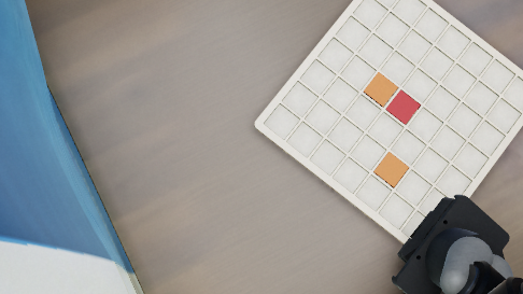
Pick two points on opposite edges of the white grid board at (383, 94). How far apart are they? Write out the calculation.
Actual size ≈ 21.7 cm
Endpoints: (317, 43), (486, 175)
Size in pixels = √((486 − 317)² + (175 − 43)²) = 214 px
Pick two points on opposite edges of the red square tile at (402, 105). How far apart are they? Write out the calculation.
Actual size ≈ 2.7 cm
Endpoints: (395, 117), (410, 96)
Size in pixels = √((410 − 395)² + (117 − 96)²) = 26 px
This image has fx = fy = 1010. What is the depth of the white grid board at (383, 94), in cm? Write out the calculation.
Depth = focal length × actual size ÷ size in pixels = 1010 × 21.7 ÷ 214 = 102.4 cm
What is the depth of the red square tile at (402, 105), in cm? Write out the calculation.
Depth = focal length × actual size ÷ size in pixels = 1010 × 2.7 ÷ 26 = 104.9 cm
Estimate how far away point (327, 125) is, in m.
1.02
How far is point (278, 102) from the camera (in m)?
1.01
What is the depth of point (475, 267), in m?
0.80
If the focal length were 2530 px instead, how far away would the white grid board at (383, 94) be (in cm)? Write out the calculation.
Depth = focal length × actual size ÷ size in pixels = 2530 × 21.7 ÷ 214 = 256.5 cm
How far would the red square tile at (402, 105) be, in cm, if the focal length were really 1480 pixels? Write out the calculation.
Depth = focal length × actual size ÷ size in pixels = 1480 × 2.7 ÷ 26 = 153.7 cm
